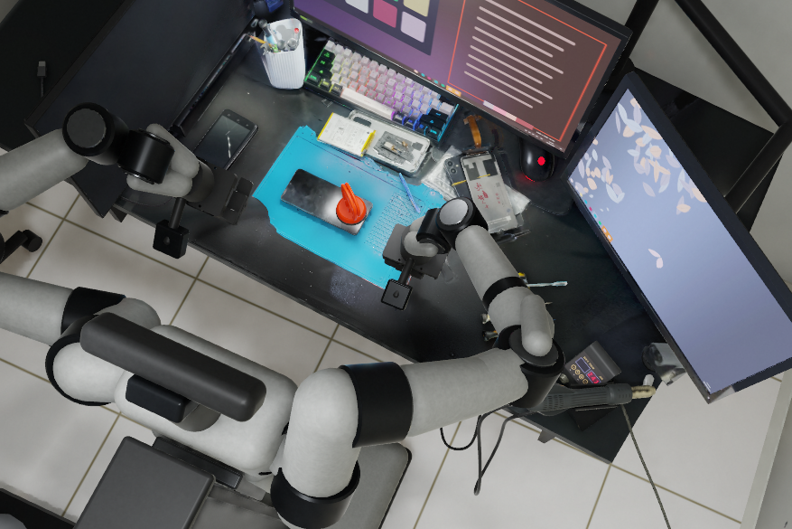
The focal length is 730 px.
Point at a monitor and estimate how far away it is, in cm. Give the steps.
Location: (722, 310)
Endpoints: (592, 125), (770, 377)
Apparent span = sqrt((770 - 592)^2 + (377 - 125)^2) = 309 px
Actual span: about 46.1 cm
Depth = focal length * actual span / apparent span = 730 * 46.1 / 309 = 108.9 cm
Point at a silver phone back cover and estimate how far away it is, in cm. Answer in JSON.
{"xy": [420, 150], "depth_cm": 141.7}
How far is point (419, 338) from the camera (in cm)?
133.7
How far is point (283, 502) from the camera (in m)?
0.829
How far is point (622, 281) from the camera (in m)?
1.387
